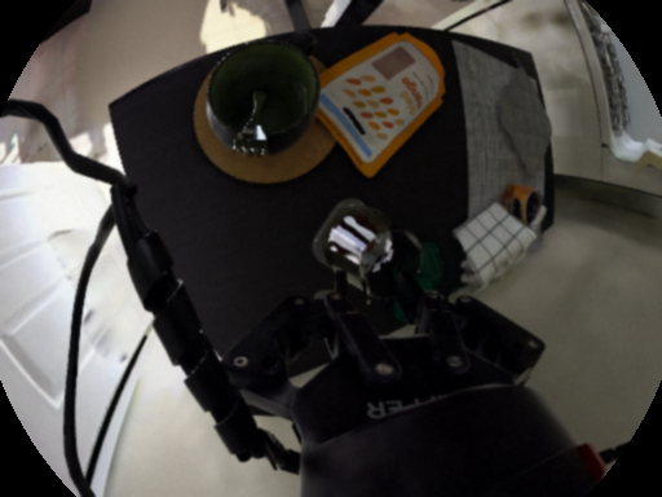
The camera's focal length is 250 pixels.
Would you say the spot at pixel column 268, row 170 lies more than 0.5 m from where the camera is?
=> nope
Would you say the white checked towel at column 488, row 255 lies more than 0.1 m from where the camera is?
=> yep
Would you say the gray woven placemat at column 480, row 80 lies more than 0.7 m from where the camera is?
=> nope
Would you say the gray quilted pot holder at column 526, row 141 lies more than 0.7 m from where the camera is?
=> nope
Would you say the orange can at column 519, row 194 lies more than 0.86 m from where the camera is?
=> nope
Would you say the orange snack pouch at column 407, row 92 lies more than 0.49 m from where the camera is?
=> nope
